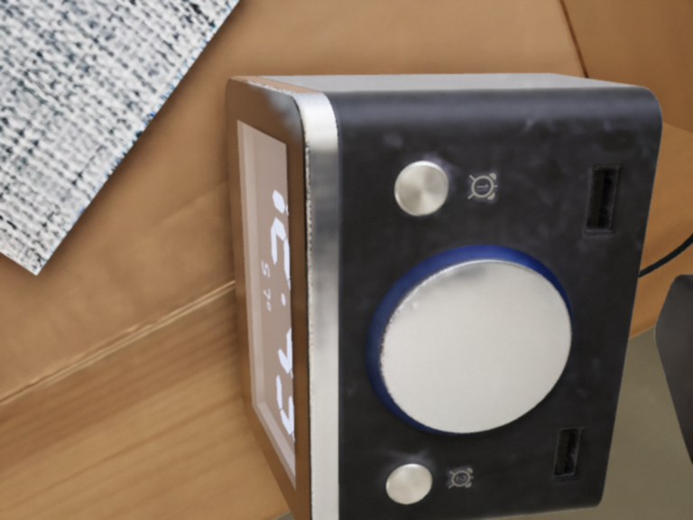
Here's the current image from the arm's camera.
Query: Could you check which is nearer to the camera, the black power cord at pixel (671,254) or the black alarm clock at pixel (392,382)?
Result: It's the black alarm clock.
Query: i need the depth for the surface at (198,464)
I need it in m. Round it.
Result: 0.21 m.
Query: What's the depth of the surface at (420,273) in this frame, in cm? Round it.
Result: I'd estimate 12 cm.
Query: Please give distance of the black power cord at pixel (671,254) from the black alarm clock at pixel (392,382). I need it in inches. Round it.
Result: Just about 4 in.
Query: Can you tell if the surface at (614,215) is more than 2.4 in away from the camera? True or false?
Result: true
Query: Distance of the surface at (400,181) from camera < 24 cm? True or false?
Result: true
